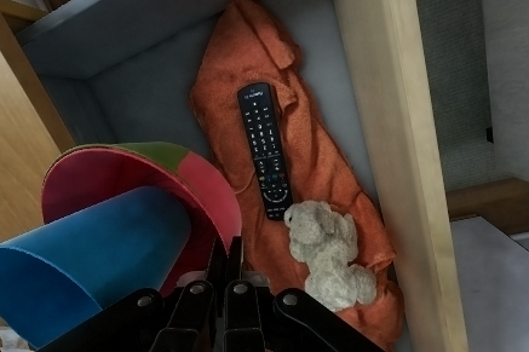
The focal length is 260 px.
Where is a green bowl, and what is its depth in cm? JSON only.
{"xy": [167, 156], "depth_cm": 13.1}
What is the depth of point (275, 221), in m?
0.442
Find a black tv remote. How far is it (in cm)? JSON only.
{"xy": [256, 107], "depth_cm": 37.4}
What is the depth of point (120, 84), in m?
0.427
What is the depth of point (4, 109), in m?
0.225
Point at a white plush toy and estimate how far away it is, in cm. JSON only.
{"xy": [315, 228], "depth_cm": 36.0}
